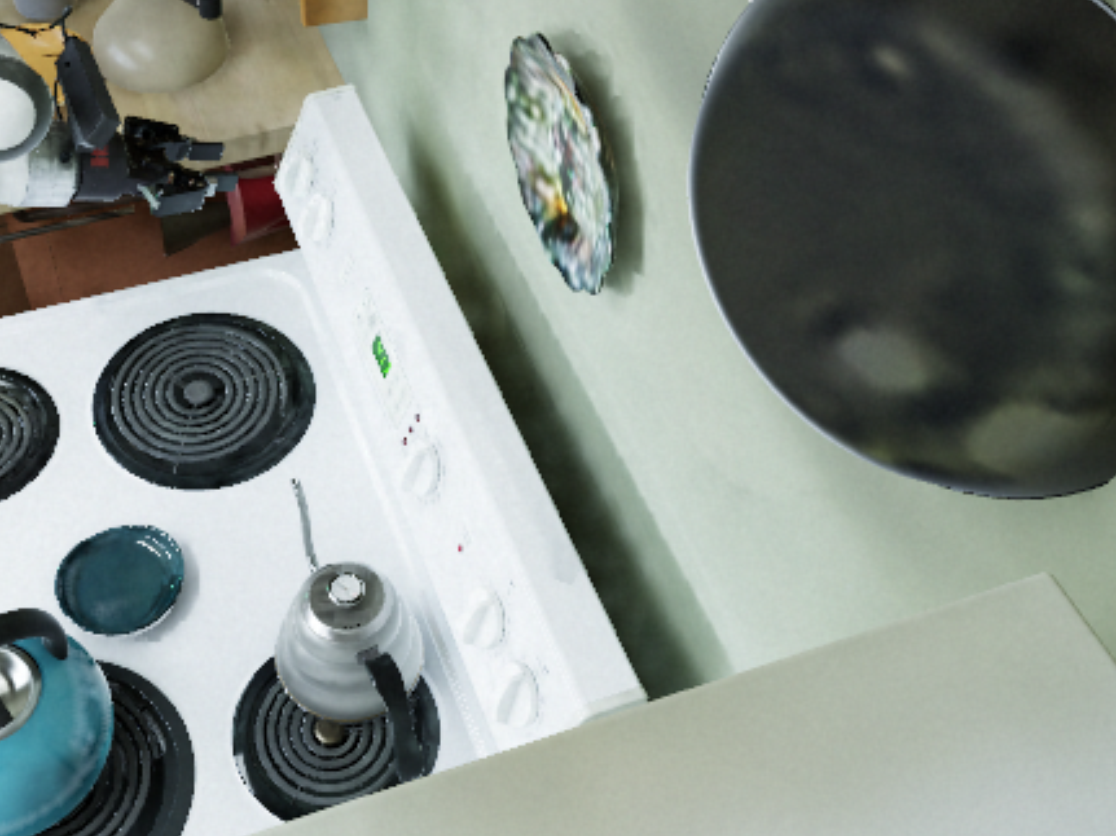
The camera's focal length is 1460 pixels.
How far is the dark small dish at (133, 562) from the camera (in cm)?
143.7
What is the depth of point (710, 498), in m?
1.12
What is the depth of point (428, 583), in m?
1.45
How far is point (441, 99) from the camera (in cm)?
156.6
